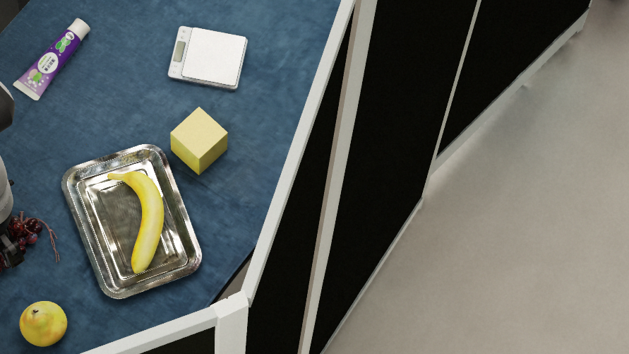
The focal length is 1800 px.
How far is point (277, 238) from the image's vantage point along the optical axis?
6.841 feet

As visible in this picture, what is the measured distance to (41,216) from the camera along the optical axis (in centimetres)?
304.4

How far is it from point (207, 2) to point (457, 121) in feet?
2.290

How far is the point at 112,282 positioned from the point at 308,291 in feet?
1.123

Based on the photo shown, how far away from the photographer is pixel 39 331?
9.515ft

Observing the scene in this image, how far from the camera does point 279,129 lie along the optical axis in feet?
10.279

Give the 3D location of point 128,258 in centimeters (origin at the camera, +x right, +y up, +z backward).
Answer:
(-31.3, -13.8, -302.0)

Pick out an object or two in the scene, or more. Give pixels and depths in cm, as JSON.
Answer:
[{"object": "toothpaste tube", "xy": [60, 49], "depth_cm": 313.9}, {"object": "yellow banana", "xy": [140, 186], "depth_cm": 304.1}, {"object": "digital scale", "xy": [202, 53], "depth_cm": 316.5}, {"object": "yellow pear", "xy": [36, 319], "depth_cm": 288.2}, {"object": "yellow cube", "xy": [189, 138], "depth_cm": 304.1}]

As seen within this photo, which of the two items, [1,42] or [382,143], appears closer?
[382,143]

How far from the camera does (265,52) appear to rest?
3.192 m

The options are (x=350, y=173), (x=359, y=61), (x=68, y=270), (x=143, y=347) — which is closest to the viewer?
(x=143, y=347)

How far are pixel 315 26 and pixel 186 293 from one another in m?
0.556

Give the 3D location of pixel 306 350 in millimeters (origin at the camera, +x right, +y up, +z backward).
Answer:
(-15, -334, -3457)

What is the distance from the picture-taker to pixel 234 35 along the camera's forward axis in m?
3.183

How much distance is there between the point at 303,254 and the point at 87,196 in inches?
21.81

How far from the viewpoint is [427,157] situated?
3.564m

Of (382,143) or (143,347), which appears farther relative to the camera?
(382,143)

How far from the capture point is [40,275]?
3.002 m
